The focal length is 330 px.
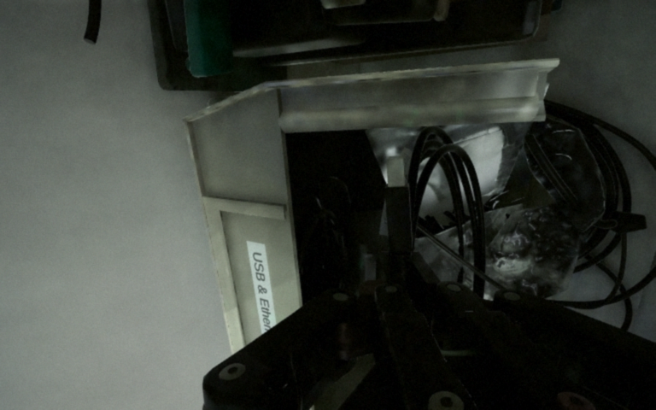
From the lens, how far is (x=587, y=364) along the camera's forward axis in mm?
94

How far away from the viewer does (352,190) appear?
25.1 centimetres

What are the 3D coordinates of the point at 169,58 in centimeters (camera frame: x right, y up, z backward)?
(-8.5, 7.9, -17.7)

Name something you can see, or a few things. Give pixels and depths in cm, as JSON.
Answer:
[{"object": "grey storage bin", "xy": [253, 283], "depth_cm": 17.0}, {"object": "black coiled cable", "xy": [405, 219], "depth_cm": 13.9}]

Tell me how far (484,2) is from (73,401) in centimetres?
27.3

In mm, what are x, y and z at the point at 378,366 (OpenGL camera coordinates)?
(13, -41, -85)

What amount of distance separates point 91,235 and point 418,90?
0.161m

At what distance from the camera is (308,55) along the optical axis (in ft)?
0.682

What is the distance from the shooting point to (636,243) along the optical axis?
293 millimetres

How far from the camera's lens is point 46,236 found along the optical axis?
143 millimetres

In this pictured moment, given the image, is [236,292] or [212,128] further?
[236,292]

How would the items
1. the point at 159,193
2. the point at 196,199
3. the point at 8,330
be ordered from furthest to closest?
1. the point at 196,199
2. the point at 159,193
3. the point at 8,330

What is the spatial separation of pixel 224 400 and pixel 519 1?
0.186m

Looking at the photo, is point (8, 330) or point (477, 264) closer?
point (8, 330)

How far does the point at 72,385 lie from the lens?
0.158 m

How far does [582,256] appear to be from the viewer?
29.2 centimetres

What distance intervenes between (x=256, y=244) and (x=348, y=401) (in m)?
0.096

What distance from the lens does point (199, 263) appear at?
0.702 ft
